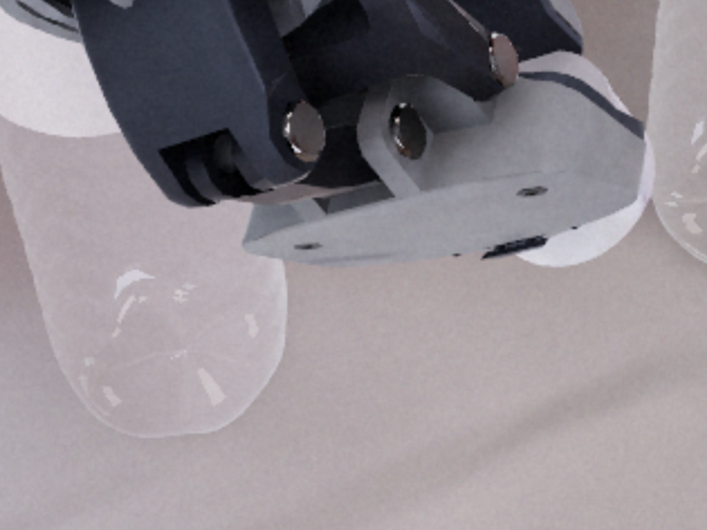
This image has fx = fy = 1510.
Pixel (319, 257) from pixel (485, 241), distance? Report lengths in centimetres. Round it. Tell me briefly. 3 centimetres
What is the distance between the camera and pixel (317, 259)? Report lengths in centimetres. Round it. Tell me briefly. Approximately 24 centimetres.
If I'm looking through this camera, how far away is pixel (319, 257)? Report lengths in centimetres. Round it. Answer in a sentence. Its depth is about 24 centimetres.
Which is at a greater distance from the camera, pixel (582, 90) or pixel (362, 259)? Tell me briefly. Looks like pixel (362, 259).
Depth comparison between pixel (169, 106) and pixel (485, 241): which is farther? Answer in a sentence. The farther one is pixel (485, 241).
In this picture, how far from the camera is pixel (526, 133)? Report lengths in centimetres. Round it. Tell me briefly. Roughly 20 centimetres from the viewpoint.
